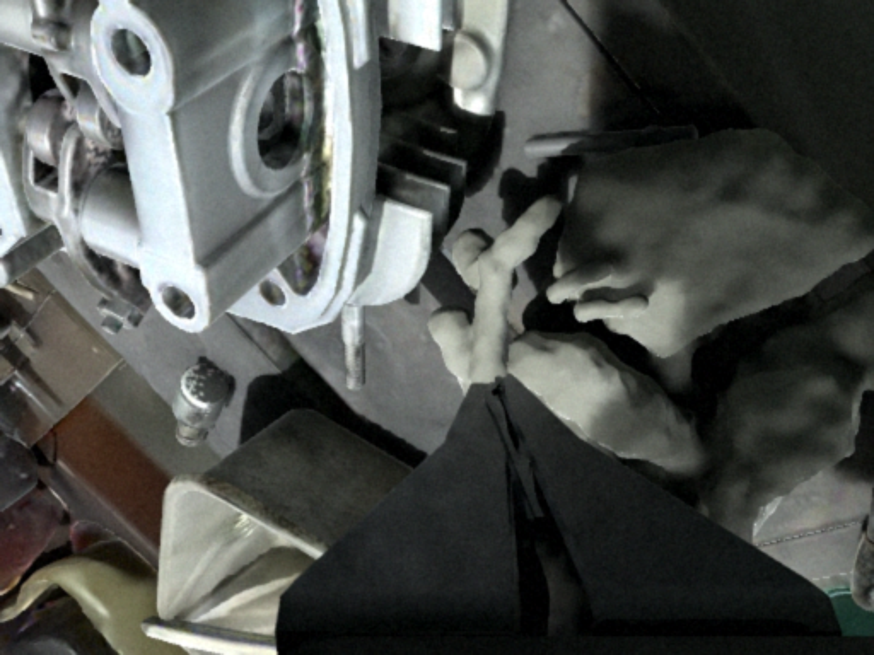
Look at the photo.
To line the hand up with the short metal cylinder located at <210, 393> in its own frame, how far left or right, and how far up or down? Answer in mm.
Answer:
98 millimetres to the left; 124 millimetres down
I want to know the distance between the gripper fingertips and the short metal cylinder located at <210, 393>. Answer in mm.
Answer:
244 millimetres
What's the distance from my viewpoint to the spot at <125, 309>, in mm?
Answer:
230 millimetres
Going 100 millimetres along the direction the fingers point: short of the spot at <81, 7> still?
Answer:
no
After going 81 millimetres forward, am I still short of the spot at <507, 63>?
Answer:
yes
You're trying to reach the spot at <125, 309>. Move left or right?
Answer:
left
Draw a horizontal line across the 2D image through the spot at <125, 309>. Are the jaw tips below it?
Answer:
yes
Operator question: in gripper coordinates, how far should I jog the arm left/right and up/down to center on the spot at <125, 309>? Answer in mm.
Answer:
82 millimetres to the left; 19 millimetres down
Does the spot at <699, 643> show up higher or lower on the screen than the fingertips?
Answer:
lower
